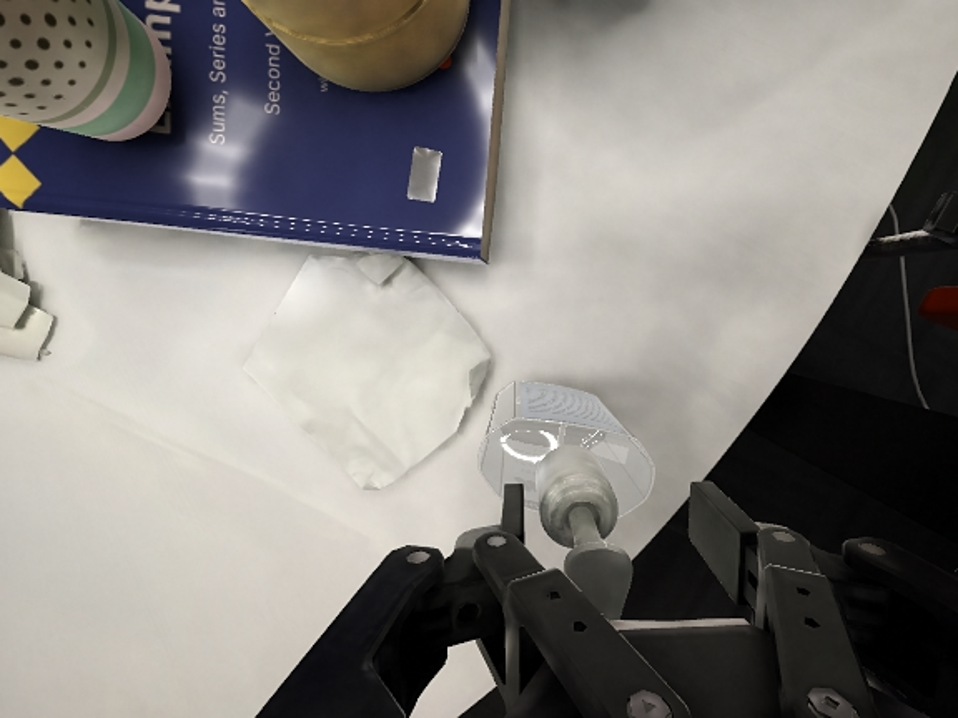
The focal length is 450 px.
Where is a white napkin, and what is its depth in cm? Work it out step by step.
Pixel: (361, 364)
Edge pixels: (292, 282), (448, 438)
Size in pixels = sqrt((448 - 292)**2 + (438 - 282)**2) = 221 px
Physical size ~ 13.4 cm
Distance = focal length * physical size / size in pixels = 450 * 13.4 / 221 = 27.3 cm
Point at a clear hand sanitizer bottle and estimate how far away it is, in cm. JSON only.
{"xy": [561, 441], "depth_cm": 18.3}
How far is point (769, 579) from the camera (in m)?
0.092
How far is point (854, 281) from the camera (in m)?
1.022
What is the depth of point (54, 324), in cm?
27.5
